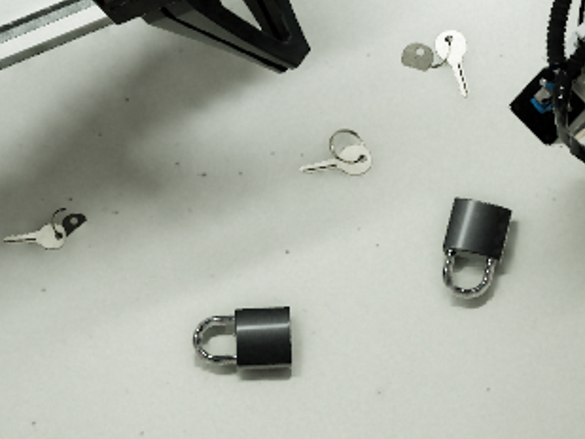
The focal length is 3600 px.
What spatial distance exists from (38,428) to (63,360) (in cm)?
3.9

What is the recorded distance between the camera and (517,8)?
6.406 feet

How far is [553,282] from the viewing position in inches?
75.10

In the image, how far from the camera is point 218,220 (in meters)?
1.92

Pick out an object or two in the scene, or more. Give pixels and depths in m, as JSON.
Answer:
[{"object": "black padlock", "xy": [472, 237], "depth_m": 1.901}, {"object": "keys", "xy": [453, 59], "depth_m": 1.943}]

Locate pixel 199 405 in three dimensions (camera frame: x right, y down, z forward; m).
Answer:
(-0.049, 0.098, 1.894)

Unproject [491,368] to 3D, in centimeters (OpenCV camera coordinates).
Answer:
(10.4, 7.8, 189.5)

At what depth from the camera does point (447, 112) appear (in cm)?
193.7

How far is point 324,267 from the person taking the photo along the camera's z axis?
75.33 inches

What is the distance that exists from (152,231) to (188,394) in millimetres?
92

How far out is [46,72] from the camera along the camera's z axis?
1.95 m

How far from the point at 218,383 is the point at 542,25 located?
0.865 ft

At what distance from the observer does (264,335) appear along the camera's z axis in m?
1.89

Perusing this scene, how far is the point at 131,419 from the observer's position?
189.2 centimetres
